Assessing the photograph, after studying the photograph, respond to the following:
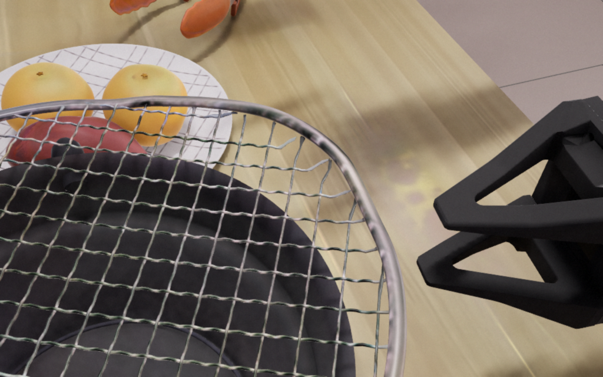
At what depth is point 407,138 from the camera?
0.567 m

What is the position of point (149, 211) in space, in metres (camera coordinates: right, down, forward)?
(-0.082, 0.013, 0.327)

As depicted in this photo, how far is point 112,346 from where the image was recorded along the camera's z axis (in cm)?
23.0

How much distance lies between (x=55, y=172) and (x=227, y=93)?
32.8 centimetres

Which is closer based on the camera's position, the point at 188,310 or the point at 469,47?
the point at 188,310

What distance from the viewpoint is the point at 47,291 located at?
1.086 feet

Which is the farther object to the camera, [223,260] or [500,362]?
[500,362]

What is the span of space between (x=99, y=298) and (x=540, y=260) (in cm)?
23.8

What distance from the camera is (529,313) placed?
44.1 cm

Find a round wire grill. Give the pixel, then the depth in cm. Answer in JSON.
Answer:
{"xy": [301, 126], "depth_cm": 29.1}

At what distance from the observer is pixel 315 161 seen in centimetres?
54.1

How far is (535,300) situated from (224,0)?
48.6 centimetres

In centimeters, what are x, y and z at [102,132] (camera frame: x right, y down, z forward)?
(-15.7, -4.4, 47.7)

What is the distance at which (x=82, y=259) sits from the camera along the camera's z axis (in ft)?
1.086

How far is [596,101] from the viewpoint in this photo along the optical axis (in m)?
0.258

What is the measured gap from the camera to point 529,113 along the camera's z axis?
5.816 feet

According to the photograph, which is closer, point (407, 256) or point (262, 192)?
point (407, 256)

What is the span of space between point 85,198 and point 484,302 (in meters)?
0.291
